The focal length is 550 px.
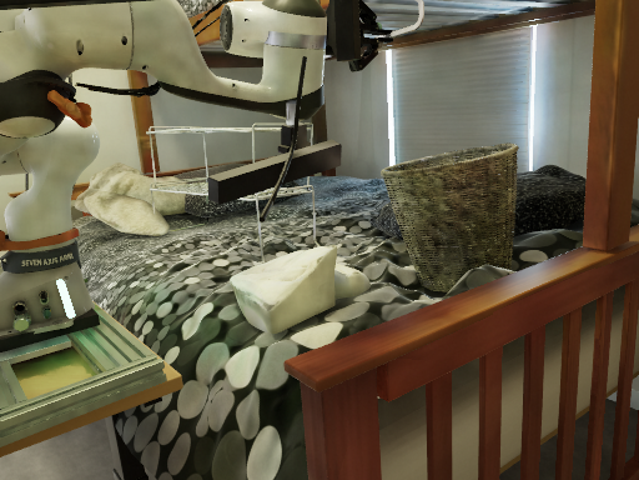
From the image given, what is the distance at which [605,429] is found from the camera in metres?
1.915

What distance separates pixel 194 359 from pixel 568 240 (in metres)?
0.908

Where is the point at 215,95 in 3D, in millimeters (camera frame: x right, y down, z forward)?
(-148, -205, 778)

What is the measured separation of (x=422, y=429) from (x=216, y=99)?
581 mm

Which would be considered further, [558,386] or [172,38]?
[558,386]

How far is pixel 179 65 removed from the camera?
2.375 feet

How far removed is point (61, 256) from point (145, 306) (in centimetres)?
32.0

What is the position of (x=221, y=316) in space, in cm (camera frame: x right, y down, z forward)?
(-20.0, 15.6, 111.3)

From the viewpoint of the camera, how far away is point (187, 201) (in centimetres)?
213.8

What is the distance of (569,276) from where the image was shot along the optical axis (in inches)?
31.05

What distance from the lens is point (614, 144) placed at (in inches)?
32.64

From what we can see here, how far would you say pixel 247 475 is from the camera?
0.820 metres

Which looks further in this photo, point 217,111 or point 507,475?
point 217,111

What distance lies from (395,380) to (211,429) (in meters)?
0.446

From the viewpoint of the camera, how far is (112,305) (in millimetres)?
1435

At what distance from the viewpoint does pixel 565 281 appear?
0.784 metres
